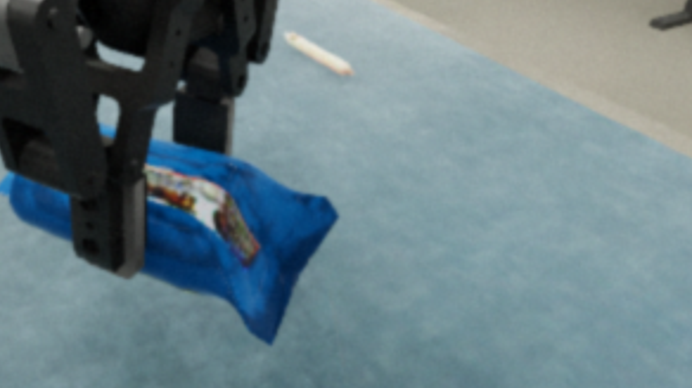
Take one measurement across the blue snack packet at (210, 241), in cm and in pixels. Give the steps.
Real size ~ 4.7 cm
Edges: (184, 292), (253, 163)
Size in the image = sqrt((253 - 184)**2 + (292 - 163)**2) = 146 px
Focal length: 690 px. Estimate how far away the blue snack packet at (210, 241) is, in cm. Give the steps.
Distance from the camera = focal length * real size / size in the image = 690 * 4.7 / 146 = 22.2 cm
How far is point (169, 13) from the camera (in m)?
0.179
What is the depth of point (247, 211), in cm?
22.5
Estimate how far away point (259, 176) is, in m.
0.232
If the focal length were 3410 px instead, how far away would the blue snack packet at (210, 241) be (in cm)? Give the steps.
Distance from the camera = focal length * real size / size in the image = 3410 * 4.7 / 146 = 109.8 cm
